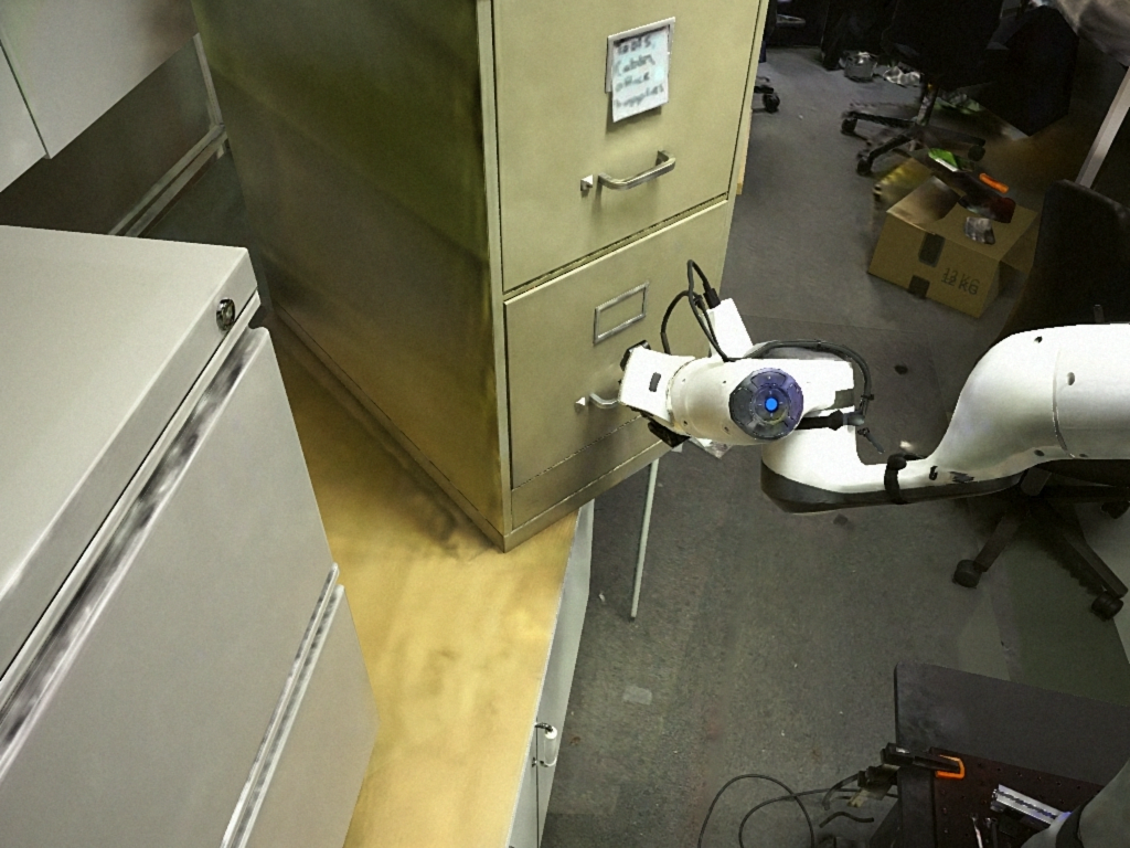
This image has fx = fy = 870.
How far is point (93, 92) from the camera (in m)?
1.16
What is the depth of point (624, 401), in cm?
93.9
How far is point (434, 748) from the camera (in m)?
1.03
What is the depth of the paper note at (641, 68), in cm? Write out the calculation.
True size ~ 7.7 cm
Edges: (641, 33), (641, 112)
Apparent size = 112 - 33 = 79 px
Distance from the camera = focal length * true size / apparent size = 870 * 7.7 / 79 = 84.8 cm
